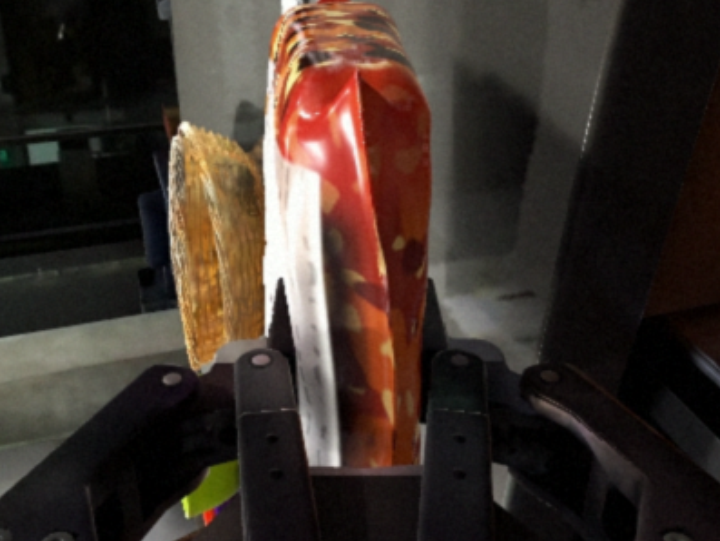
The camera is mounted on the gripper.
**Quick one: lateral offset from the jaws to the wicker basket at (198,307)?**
Left by 4.5 inches.

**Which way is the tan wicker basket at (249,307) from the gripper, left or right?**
Left.

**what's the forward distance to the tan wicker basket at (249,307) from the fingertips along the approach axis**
14.4 inches.

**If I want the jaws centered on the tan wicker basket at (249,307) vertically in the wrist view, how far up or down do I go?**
Down by 8.7 inches.

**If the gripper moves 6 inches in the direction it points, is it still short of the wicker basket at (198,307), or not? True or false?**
True.

